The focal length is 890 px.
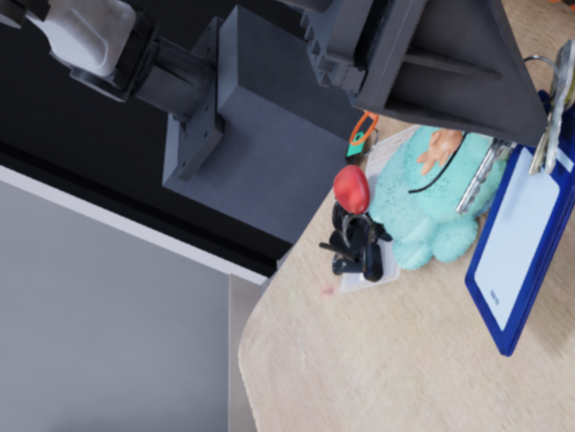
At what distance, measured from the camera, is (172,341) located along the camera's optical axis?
2.249 meters

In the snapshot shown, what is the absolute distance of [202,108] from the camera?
0.840 m

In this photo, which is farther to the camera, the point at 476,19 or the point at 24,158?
the point at 24,158

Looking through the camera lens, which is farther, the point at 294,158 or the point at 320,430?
the point at 294,158

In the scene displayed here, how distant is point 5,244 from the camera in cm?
213.7

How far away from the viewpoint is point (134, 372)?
211.2 cm

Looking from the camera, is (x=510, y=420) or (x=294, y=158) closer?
(x=510, y=420)

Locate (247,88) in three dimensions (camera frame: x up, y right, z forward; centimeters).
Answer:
(11.4, -3.6, 79.3)

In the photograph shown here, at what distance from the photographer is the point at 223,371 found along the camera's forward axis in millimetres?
2283

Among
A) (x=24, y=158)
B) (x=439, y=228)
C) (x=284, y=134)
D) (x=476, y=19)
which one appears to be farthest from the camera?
(x=24, y=158)

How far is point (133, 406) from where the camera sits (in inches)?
80.64

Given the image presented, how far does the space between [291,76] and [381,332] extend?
367mm

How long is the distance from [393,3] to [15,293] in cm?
188.7

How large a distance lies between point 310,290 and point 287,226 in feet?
0.837

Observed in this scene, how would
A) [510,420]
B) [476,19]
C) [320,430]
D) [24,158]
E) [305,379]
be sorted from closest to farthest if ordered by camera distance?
[476,19]
[510,420]
[320,430]
[305,379]
[24,158]

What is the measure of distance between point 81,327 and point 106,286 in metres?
0.160

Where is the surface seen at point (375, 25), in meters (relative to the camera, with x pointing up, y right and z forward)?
(0.070, 0.033, 0.328)

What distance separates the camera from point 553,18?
532mm

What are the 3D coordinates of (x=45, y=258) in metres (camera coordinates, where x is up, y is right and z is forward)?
(-0.103, -0.595, 2.181)

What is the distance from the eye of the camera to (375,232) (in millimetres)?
590

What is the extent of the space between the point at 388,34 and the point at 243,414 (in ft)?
6.520

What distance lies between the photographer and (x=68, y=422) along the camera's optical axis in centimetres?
192.0

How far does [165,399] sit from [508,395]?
69.14 inches
